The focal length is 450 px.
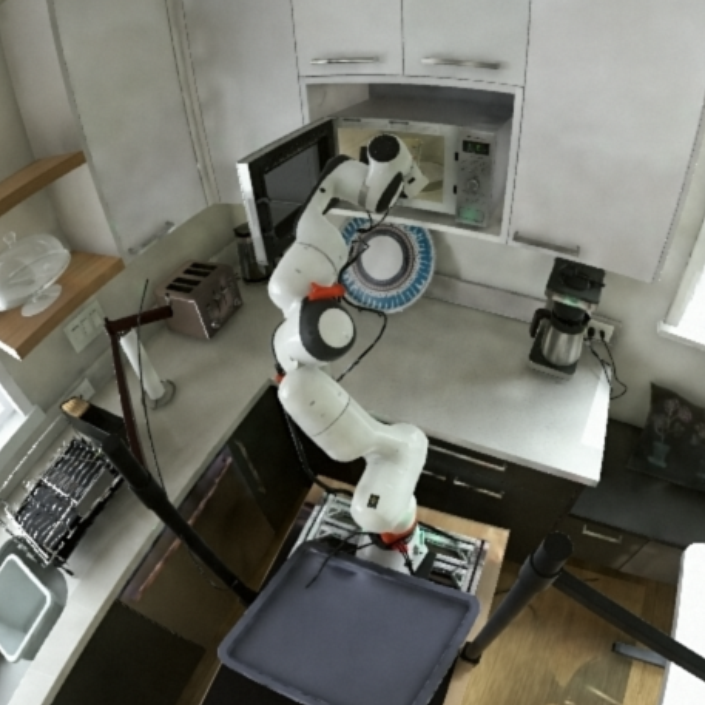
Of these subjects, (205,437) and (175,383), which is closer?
(205,437)

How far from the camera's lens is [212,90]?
118.2 centimetres

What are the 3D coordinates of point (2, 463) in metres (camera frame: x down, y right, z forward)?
(0.342, -1.222, 1.186)

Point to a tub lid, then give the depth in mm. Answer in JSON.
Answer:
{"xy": [394, 653], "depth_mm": 778}

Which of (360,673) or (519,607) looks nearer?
(519,607)

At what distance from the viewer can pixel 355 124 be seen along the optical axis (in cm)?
112.2

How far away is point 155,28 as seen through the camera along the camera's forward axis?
999 mm

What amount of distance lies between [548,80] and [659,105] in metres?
0.248

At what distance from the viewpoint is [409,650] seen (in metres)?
0.780

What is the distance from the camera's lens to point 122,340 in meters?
1.312

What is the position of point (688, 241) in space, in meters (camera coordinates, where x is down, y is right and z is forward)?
(-0.389, 1.066, 1.126)

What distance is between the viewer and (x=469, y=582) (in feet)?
3.371

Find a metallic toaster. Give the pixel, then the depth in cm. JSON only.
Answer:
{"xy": [205, 310], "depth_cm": 164.7}

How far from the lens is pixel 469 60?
0.821m

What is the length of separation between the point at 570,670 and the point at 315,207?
195.2 centimetres

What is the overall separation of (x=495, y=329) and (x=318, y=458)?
34.60 inches

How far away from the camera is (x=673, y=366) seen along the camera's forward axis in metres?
1.419

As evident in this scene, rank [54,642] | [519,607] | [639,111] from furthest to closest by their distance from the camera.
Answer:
[54,642]
[639,111]
[519,607]

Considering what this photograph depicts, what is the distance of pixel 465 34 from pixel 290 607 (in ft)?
4.362
